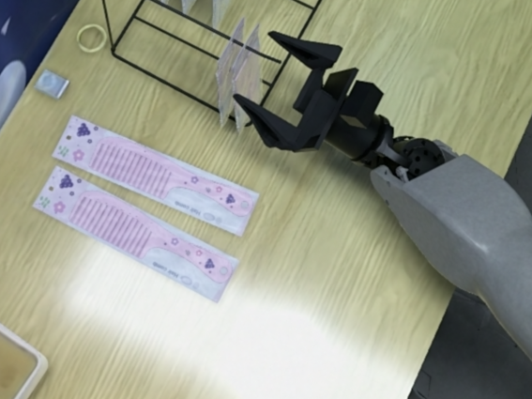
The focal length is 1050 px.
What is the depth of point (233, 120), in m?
1.344
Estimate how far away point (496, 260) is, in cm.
104.2
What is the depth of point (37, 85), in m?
1.344
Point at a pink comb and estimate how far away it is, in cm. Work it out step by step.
Location: (90, 219)
Edge pixels: (124, 255), (148, 210)
Apparent size = √((148 - 124)² + (255 - 210)²) = 51 px
Real size ≈ 6.1 cm
Depth = focal length · real size / apparent size = 1050 · 6.1 / 51 = 125.6 cm
